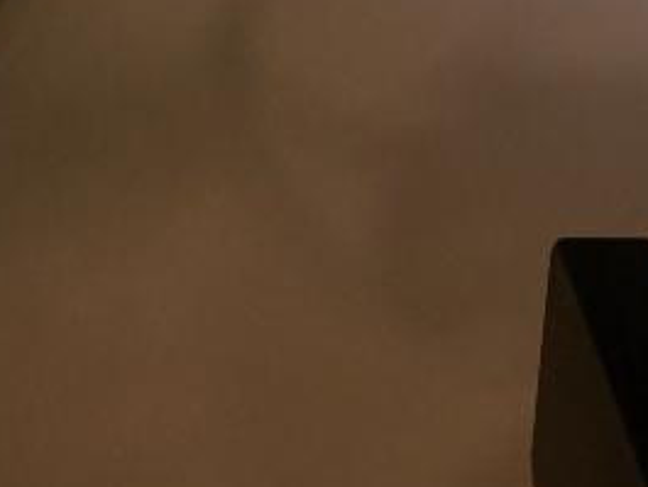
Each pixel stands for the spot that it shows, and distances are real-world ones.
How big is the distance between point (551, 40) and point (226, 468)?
0.674 ft

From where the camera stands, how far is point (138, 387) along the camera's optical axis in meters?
0.534

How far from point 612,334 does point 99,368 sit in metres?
0.447

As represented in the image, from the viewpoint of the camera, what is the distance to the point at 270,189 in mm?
496

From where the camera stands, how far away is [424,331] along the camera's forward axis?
54.4 cm

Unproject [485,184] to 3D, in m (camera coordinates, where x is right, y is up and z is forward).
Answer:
(0.057, 0.021, 0.517)

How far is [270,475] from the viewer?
573 millimetres

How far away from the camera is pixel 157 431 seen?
0.548 m

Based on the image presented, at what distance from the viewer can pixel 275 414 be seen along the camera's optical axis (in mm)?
554

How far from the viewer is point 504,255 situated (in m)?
0.532

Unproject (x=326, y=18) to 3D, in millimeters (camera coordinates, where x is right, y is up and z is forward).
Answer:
(1, 71, 459)

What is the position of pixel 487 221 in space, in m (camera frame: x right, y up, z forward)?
(0.058, 0.008, 0.524)

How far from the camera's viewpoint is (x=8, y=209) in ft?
1.590

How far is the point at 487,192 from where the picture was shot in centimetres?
51.8
